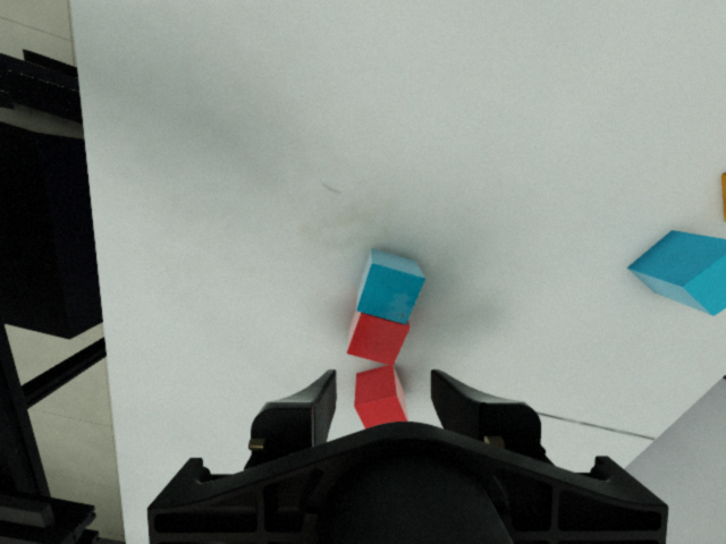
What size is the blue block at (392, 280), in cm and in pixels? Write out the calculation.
True span ≈ 5.2 cm
Edge pixels: (381, 318), (400, 256)
Span in the image = √((400 - 381)² + (318 - 256)²) = 65 px
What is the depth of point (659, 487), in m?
0.260
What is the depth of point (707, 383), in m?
0.243
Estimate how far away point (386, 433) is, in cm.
7.7
